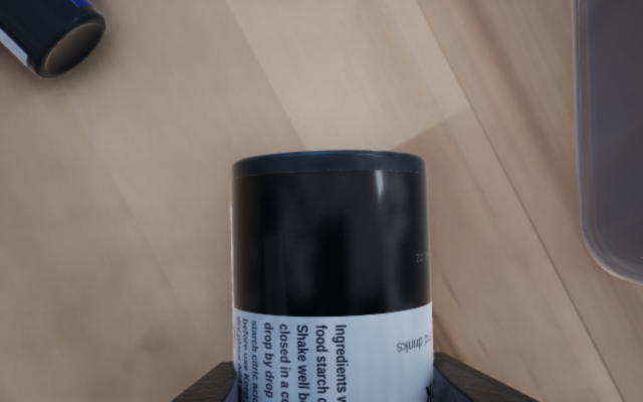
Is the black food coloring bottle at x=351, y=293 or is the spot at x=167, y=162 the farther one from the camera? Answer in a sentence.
Ranking the black food coloring bottle at x=351, y=293 and the spot at x=167, y=162 by depth, the farther comes out as the spot at x=167, y=162.
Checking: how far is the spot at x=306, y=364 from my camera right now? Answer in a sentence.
Along the camera's viewing axis, the spot at x=306, y=364 is 0.084 m out.
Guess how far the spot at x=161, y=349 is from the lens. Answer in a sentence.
Along the camera's viewing axis, the spot at x=161, y=349 is 0.134 m out.
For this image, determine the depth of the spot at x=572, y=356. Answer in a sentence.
The camera is separated from the spot at x=572, y=356 by 0.151 m.
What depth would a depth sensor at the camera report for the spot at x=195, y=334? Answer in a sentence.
Measured from the camera, the spot at x=195, y=334 is 0.136 m away.
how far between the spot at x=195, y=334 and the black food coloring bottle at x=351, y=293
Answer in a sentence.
The Euclidean distance from the spot at x=195, y=334 to the black food coloring bottle at x=351, y=293 measures 0.065 m.
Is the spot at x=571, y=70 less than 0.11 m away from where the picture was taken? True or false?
false
